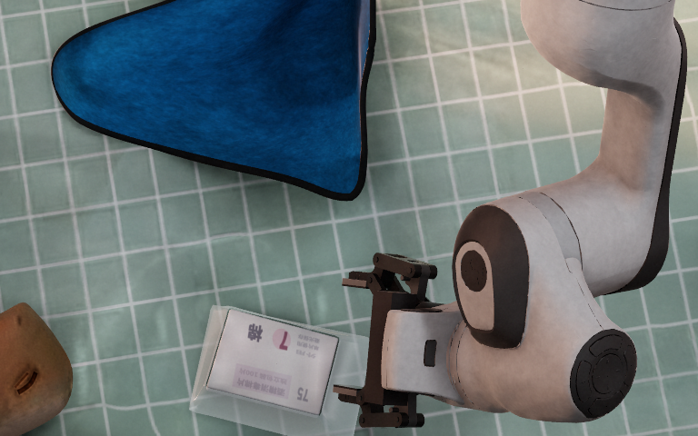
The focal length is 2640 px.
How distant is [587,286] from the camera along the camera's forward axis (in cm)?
202.3

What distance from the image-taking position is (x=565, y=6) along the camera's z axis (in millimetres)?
1876

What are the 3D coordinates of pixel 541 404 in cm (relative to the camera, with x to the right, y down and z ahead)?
(14.7, 14.3, 202.4)

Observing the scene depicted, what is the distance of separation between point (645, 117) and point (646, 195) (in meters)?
0.076

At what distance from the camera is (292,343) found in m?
2.353

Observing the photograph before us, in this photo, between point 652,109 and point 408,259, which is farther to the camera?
point 408,259

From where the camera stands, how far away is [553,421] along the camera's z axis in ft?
6.698

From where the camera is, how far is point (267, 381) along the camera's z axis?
92.27 inches

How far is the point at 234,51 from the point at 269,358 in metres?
0.281

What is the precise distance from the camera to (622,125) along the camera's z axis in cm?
203.7

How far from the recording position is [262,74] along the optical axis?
2.416 m

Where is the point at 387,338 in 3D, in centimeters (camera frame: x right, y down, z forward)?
(3.1, 9.5, 209.1)

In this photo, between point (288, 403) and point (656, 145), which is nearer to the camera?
point (656, 145)

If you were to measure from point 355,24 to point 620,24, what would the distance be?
23.08 inches

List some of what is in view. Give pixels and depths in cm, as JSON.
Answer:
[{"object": "blue cloth", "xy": [259, 101], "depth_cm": 240.8}, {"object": "white rectangular box", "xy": [259, 389], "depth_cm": 234.1}]

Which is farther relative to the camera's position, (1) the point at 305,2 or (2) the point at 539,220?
(1) the point at 305,2

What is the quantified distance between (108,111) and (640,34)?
656mm

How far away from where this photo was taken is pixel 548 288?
2006mm
